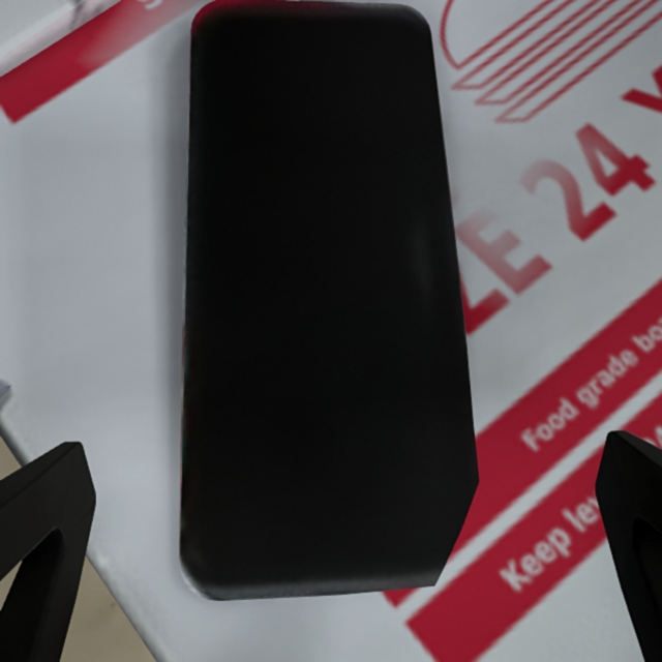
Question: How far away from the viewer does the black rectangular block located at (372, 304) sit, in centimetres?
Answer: 18.7 centimetres

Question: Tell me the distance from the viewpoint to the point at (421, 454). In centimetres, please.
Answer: 17.9 centimetres

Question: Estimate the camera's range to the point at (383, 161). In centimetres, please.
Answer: 19.8 centimetres

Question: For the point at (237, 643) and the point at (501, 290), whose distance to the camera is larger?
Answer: the point at (501, 290)

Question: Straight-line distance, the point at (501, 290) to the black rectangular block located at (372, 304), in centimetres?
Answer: 3.8 centimetres

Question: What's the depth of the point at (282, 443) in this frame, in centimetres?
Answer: 17.7 centimetres

